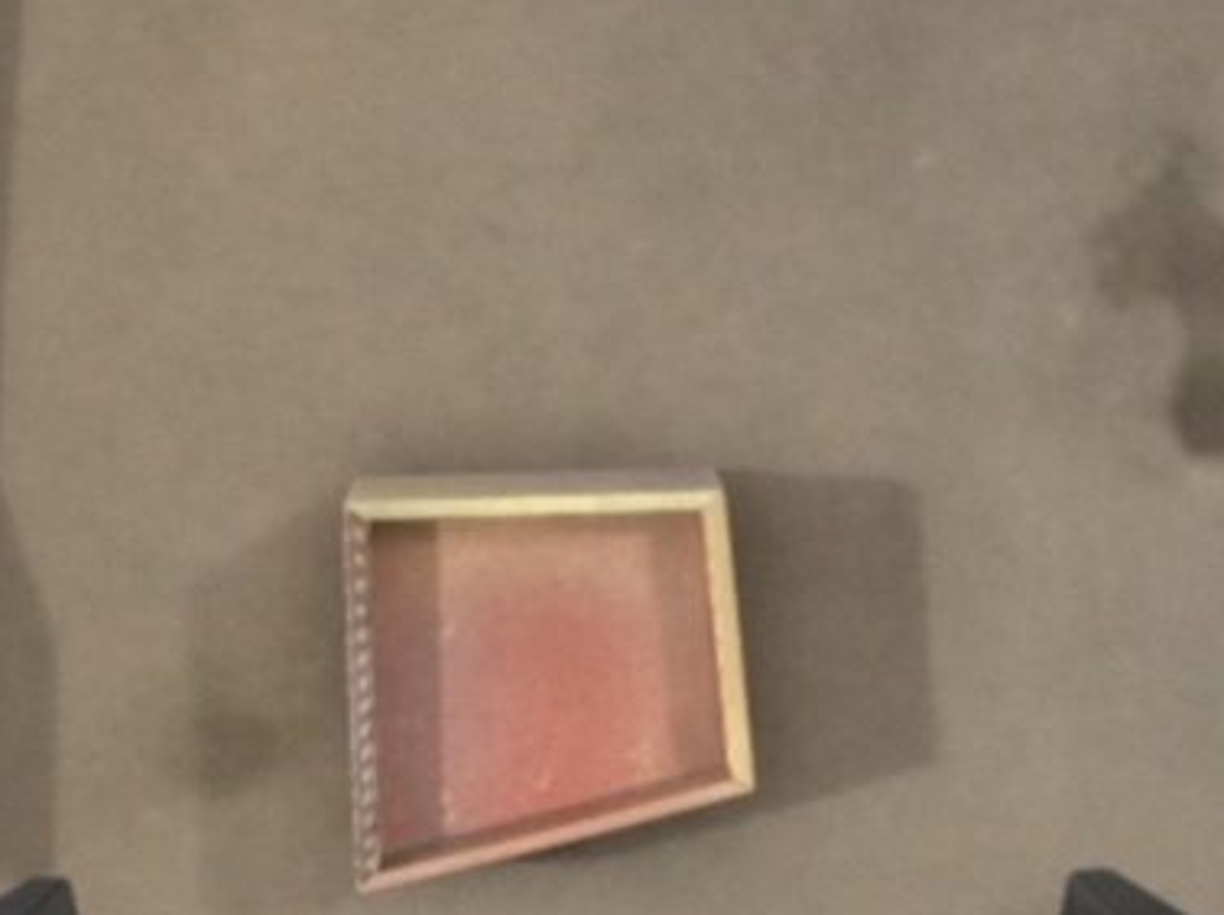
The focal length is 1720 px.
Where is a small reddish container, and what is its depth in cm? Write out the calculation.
Pixel: (524, 702)
Edges: (351, 685), (742, 667)
Apparent span = sqrt((742 - 351)^2 + (685 - 667)^2) = 391 px
Real span: about 4.0 cm
Depth = focal length * real span / apparent span = 1720 * 4.0 / 391 = 17.6 cm
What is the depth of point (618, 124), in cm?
17.5
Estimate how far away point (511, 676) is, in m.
0.175
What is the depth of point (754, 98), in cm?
17.5
